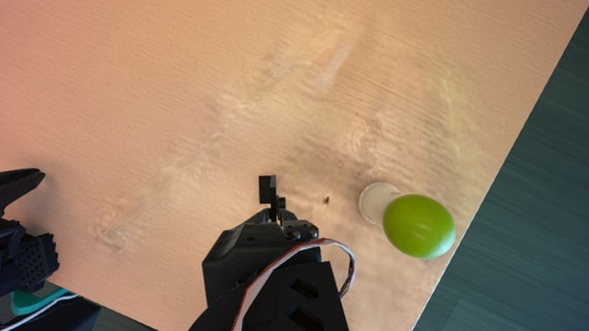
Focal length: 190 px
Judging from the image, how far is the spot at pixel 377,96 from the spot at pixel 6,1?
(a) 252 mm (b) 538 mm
(b) 538 mm
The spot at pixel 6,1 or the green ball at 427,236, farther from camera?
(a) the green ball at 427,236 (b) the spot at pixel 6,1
(b) the spot at pixel 6,1
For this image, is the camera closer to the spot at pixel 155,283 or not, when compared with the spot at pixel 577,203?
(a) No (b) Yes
(b) Yes
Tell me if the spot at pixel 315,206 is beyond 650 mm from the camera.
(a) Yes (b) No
(b) No
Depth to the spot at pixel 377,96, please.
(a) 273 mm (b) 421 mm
(a) 273 mm
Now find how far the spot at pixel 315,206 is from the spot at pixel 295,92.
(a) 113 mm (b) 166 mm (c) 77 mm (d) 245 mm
(b) 166 mm
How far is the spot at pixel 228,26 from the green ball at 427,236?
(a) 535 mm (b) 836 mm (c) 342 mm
(c) 342 mm
